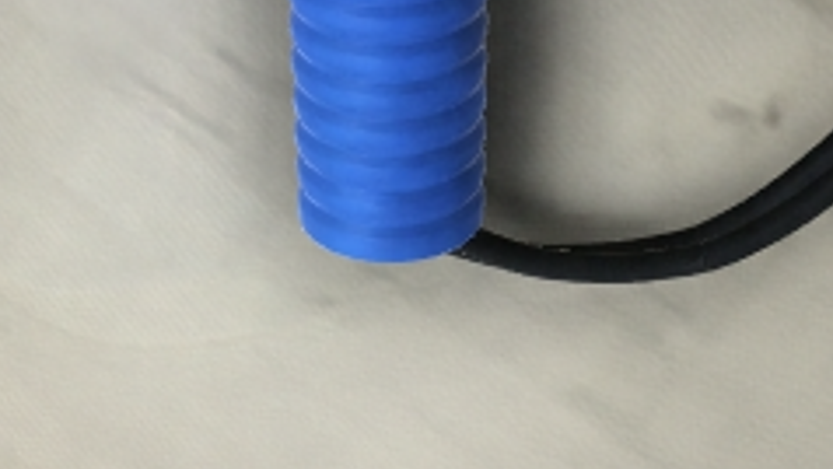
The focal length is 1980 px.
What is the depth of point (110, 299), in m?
0.193
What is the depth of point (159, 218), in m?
0.188
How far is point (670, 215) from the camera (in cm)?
18.7
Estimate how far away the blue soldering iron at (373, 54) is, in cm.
16.2
